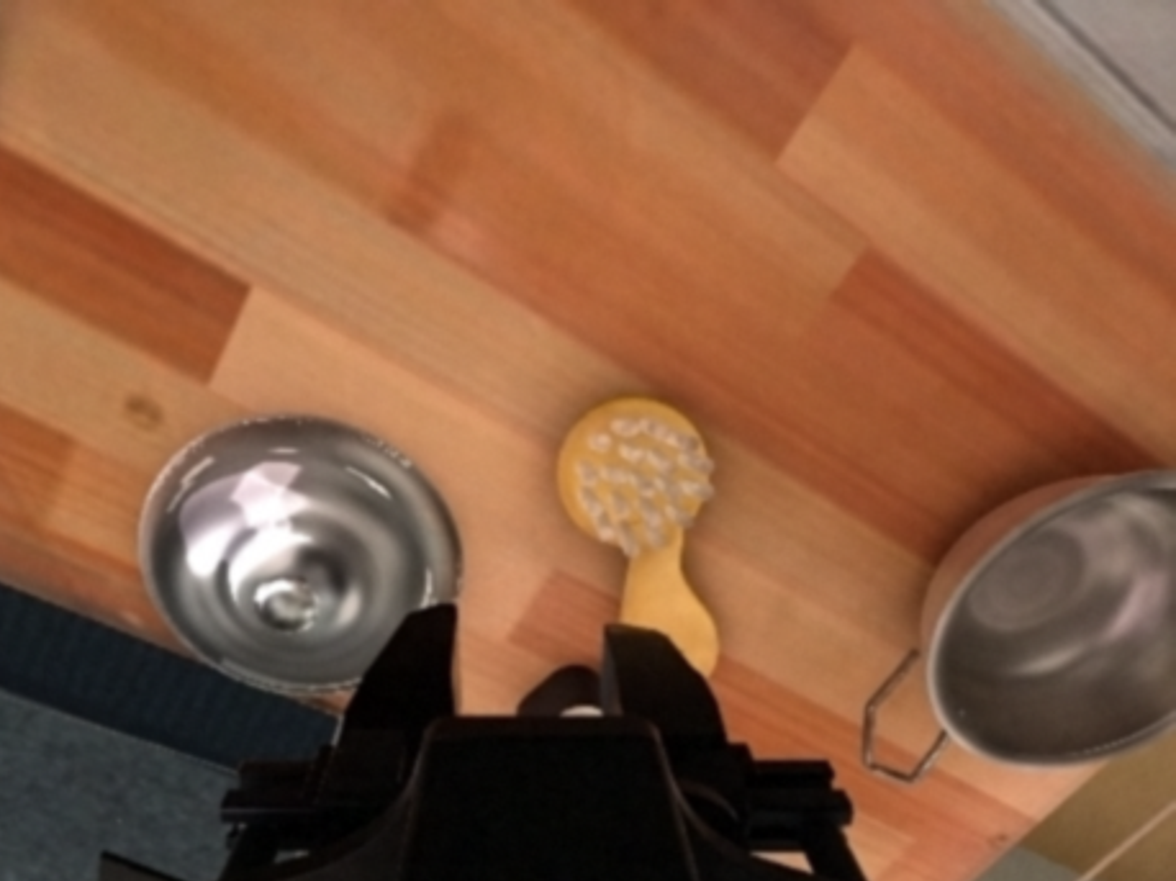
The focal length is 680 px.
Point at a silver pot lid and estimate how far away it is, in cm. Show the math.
Pixel: (347, 522)
Edges: (182, 640), (405, 456)
Size in pixels = √((405 − 182)² + (640 − 456)²) = 289 px
Real size ≈ 8.4 cm
Distance from the camera = focal length × real size / size in pixels = 680 × 8.4 / 289 = 19.8 cm
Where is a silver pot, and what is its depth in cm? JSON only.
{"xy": [1092, 684], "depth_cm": 21.1}
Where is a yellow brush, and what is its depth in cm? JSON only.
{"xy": [620, 491], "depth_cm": 17.7}
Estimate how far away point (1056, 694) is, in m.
0.214
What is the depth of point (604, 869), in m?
0.062
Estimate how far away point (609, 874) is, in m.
0.062
